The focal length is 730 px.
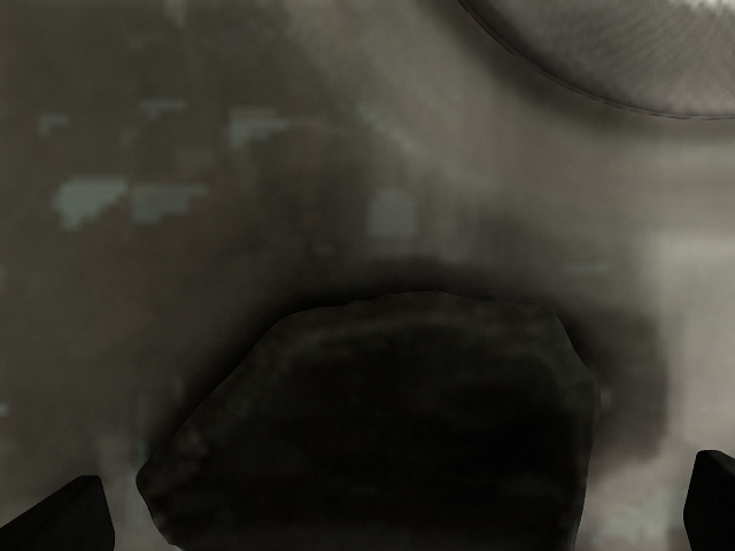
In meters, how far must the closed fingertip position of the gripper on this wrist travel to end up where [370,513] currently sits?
0.005

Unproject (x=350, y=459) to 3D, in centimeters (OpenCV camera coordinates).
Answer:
(-0.2, 2.7, 10.5)

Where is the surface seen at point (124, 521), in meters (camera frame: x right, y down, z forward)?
(-0.042, 0.042, 0.125)

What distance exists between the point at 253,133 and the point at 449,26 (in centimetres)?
2.8

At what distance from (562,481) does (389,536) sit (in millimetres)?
28

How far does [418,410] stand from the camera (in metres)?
0.10

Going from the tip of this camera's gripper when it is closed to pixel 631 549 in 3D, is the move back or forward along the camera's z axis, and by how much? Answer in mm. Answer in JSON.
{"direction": "forward", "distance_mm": 19}

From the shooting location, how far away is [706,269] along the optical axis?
4.09 inches

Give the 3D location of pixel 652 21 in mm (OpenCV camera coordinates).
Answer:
(35, -31, 89)

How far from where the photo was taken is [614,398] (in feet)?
0.38

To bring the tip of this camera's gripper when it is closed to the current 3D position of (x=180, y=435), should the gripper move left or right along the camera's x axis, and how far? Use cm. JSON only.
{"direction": "left", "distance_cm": 3.2}

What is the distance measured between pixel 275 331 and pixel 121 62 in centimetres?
3.9

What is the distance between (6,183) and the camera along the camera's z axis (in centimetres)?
9.3

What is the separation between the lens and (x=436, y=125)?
0.305 feet

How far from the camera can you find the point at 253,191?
9.5 cm

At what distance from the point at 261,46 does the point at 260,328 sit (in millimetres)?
40

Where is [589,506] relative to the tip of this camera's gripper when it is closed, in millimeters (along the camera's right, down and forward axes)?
(34, 6, 14)

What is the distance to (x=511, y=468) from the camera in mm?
106

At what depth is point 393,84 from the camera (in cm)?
9.0

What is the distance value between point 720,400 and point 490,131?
0.06 m

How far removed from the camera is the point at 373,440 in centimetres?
10.3
